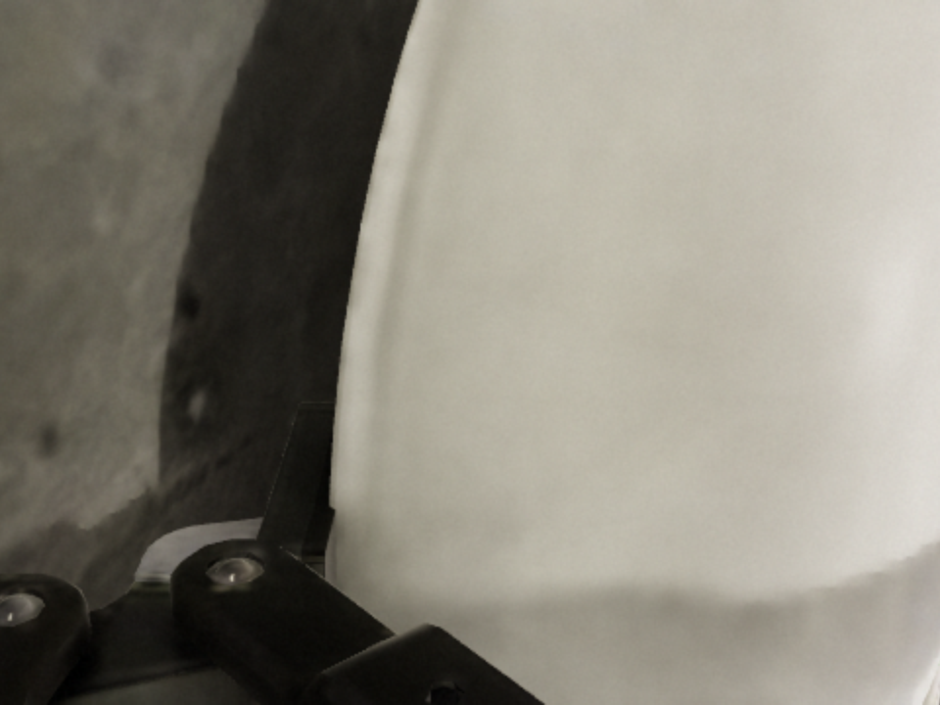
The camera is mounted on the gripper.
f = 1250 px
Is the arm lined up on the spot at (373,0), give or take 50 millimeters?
no
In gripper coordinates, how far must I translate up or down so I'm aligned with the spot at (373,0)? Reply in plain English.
It's 57 millimeters up in the gripper's frame.
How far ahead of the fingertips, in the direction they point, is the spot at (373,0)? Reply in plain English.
9 millimeters.
